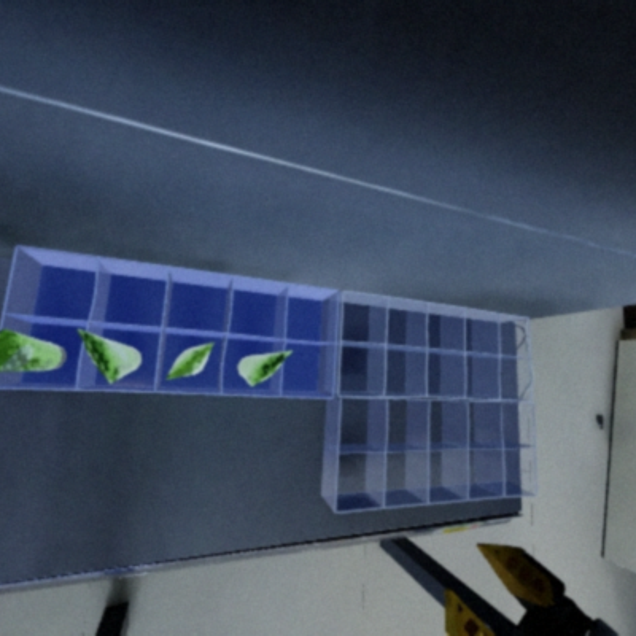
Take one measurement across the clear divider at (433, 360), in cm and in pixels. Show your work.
Physical size: about 14.2 cm
Endpoints: (433, 397), (435, 303)
Apparent size = sqrt((435 - 433)^2 + (397 - 303)^2) = 94 px
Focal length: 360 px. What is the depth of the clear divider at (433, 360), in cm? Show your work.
Depth = focal length * physical size / apparent size = 360 * 14.2 / 94 = 54.4 cm
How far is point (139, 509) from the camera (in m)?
0.378
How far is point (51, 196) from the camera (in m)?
0.224
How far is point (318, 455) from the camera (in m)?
0.458
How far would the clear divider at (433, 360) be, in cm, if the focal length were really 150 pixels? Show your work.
Depth = focal length * physical size / apparent size = 150 * 14.2 / 94 = 22.7 cm
